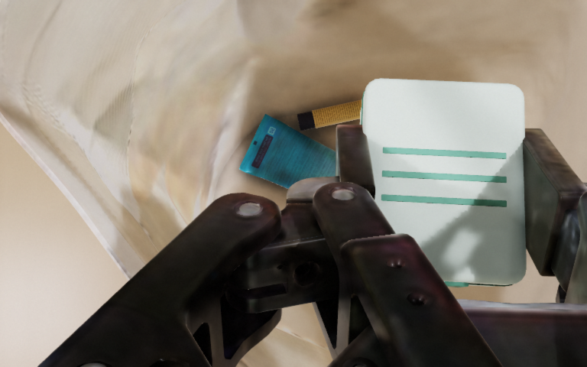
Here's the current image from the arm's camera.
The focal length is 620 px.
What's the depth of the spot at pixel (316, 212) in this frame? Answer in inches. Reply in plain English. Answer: It's roughly 4.8 in from the lens.
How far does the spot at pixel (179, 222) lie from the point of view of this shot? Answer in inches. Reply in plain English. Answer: The spot at pixel (179, 222) sits about 14.9 in away.
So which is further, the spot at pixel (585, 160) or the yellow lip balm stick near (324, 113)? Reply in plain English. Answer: It's the yellow lip balm stick near (324, 113).
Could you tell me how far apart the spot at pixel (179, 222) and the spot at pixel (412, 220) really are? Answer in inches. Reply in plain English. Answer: roughly 9.7 in
